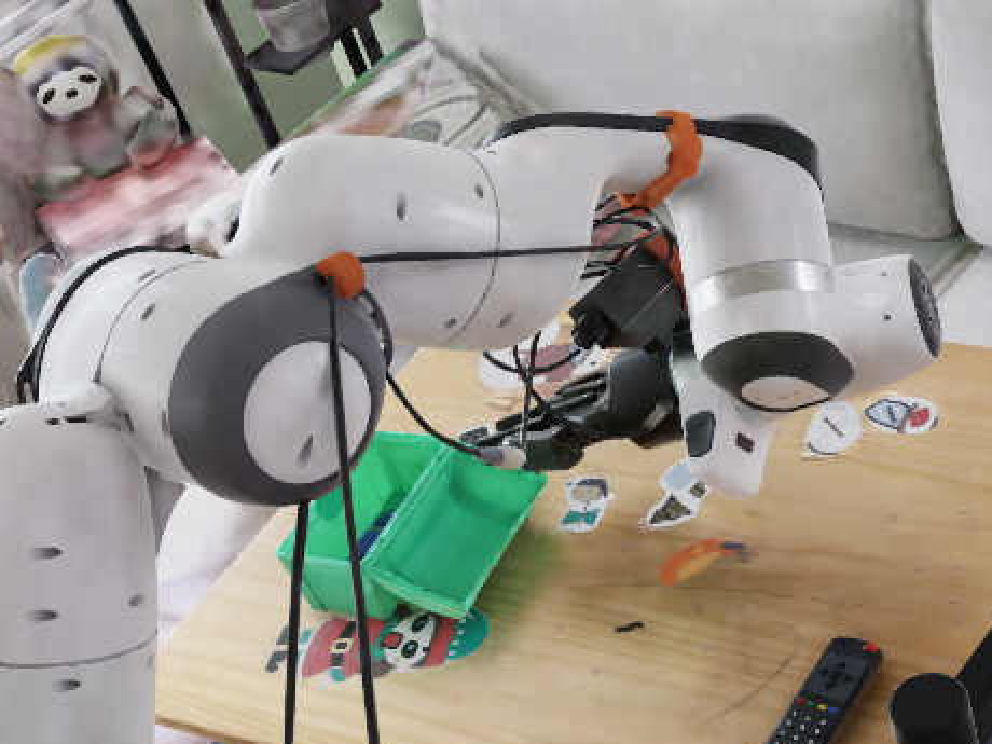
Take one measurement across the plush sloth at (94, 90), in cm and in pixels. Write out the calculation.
Physical size ≈ 20.6 cm
Opposite edges: (88, 34), (104, 178)
Size in the image = √((104 − 88)² + (178 − 34)²) = 145 px
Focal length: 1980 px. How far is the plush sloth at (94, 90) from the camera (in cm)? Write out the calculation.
Depth = focal length × physical size / size in the image = 1980 × 20.6 / 145 = 281.3 cm
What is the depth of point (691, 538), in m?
1.412
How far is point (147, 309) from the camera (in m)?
0.948
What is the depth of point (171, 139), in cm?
285.0
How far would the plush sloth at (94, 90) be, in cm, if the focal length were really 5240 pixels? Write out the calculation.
Depth = focal length × physical size / size in the image = 5240 × 20.6 / 145 = 744.4 cm
